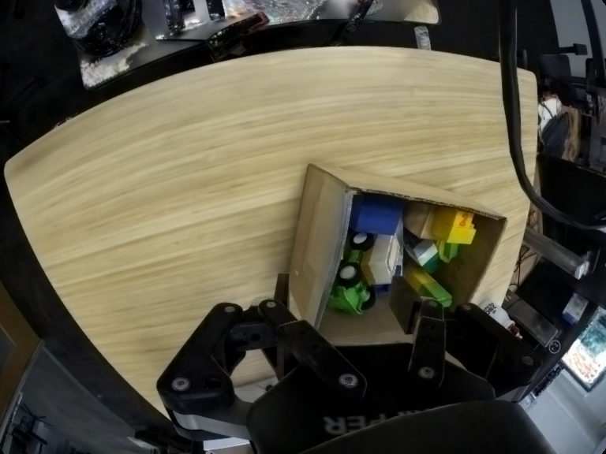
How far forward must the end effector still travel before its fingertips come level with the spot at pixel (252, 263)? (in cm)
14.1 centimetres

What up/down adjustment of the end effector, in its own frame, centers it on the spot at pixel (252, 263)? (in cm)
down 4.0 centimetres

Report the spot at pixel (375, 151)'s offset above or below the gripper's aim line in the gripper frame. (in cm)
up 9.6 centimetres

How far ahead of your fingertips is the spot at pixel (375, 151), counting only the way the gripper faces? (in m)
0.151 metres

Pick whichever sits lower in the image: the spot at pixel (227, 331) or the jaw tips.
the spot at pixel (227, 331)

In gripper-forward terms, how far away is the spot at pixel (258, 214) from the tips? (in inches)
5.2 inches

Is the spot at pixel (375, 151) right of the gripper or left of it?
right

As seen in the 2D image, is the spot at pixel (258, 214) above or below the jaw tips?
above

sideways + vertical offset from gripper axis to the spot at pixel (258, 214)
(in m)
left 0.075 metres and up 0.023 metres

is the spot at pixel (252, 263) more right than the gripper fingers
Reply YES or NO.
NO

